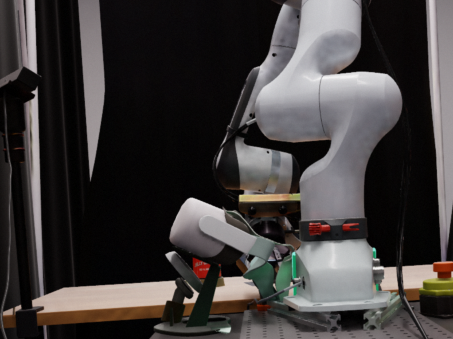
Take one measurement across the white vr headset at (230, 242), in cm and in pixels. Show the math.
Actual span ≈ 23.5 cm
Edge pixels: (178, 211), (291, 279)
Span in the image = sqrt((291 - 178)^2 + (279 - 211)^2) = 132 px
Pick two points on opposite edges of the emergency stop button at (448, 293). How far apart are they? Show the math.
Actual span ≈ 10.3 cm
Edge pixels: (448, 261), (448, 318)
Span in the image = 318 - 261 = 57 px
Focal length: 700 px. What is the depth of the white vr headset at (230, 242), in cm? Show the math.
Distance from the camera = focal length * actual span / span in the image = 700 * 23.5 / 132 = 124.6 cm
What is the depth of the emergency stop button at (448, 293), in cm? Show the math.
Distance from the camera = focal length * actual span / span in the image = 700 * 10.3 / 57 = 126.5 cm
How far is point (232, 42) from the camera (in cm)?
228.6
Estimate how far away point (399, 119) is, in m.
2.381
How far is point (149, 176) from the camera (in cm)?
229.6
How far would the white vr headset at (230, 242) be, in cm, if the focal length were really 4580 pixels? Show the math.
Distance from the camera = focal length * actual span / span in the image = 4580 * 23.5 / 132 = 815.4 cm
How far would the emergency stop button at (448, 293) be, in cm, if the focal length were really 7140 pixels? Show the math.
Distance from the camera = focal length * actual span / span in the image = 7140 * 10.3 / 57 = 1290.2 cm
